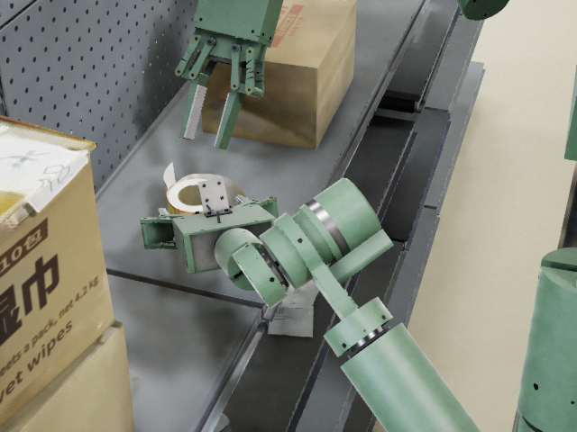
camera range to pixel (378, 145): 1.86 m
distance from pixel (438, 259) to pixel (187, 73): 1.70 m
farther from camera (pixel (438, 259) vs pixel (306, 68)): Pixel (438, 259)
which nearer pixel (550, 248) vs pixel (298, 188): Pixel (298, 188)
estimated depth of pixel (187, 73): 1.20 m
